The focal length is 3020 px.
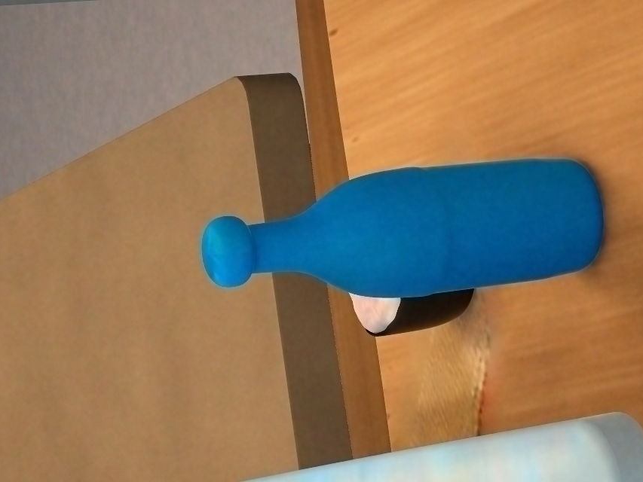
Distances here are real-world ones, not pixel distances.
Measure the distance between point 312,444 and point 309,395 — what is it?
0.057 ft

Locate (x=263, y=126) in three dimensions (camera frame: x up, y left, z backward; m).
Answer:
(0.040, 0.020, -1.054)

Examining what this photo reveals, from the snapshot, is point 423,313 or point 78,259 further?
point 78,259

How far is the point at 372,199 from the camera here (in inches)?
29.91

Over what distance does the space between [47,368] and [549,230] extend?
0.53 m

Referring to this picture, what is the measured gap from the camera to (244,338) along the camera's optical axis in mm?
1073

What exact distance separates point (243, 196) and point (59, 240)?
0.20 metres

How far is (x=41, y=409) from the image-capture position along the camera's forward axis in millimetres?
1283

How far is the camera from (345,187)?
76.5 centimetres

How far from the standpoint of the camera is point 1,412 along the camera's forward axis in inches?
52.49

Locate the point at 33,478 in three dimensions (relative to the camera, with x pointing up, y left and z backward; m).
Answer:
(-0.103, 0.124, -1.300)

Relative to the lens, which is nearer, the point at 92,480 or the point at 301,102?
the point at 301,102

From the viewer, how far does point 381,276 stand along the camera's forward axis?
2.495 ft

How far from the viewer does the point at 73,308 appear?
123.5 cm

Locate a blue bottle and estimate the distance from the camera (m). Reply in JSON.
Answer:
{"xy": [501, 239], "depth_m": 0.770}

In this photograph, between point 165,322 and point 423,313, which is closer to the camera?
point 423,313

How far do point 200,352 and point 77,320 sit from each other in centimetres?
13.1

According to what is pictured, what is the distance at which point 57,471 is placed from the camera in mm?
1271
